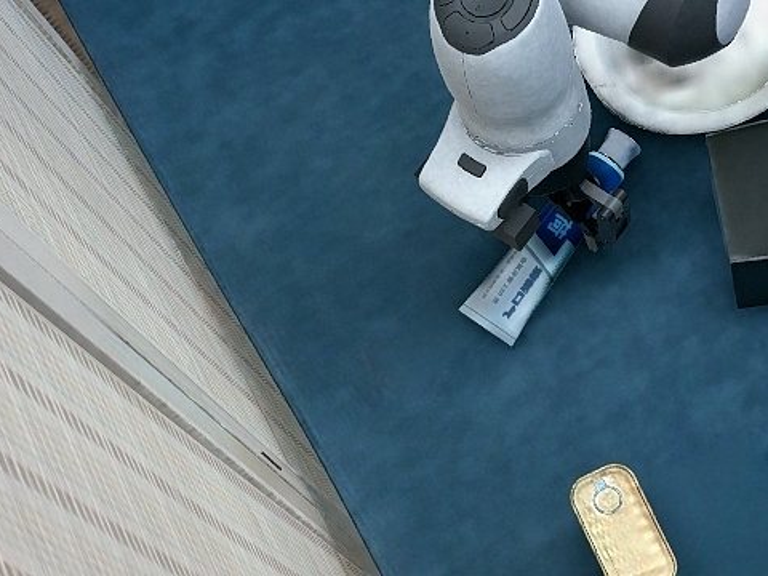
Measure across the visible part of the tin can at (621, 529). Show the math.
True size ~ 5.0 cm
Endpoints: (590, 545), (654, 513)
Size in the image = sqrt((654 - 590)**2 + (545 - 513)**2) = 72 px
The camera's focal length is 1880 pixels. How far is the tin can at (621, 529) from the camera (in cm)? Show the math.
Distance = focal length * true size / size in the image = 1880 * 5.0 / 72 = 130.6 cm
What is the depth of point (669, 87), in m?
1.52
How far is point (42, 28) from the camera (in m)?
1.56
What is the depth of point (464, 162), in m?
1.28
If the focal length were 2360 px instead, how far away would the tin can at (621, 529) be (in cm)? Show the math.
Distance = focal length * true size / size in the image = 2360 * 5.0 / 72 = 163.9 cm
